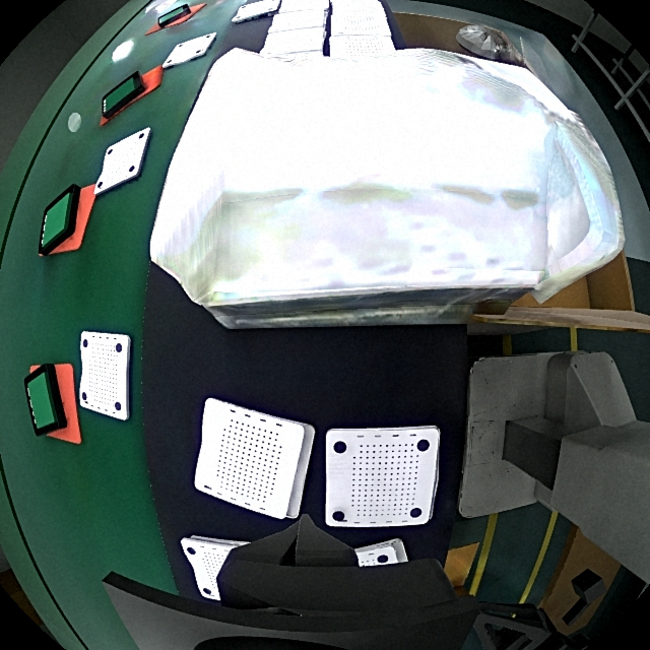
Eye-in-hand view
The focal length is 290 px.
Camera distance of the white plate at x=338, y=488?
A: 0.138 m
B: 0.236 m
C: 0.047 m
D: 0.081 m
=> B
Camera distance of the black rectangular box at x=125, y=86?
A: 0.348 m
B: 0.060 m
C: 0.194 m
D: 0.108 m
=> A
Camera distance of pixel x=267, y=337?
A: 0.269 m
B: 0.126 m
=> A
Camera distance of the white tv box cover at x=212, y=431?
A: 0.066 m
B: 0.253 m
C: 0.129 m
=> B
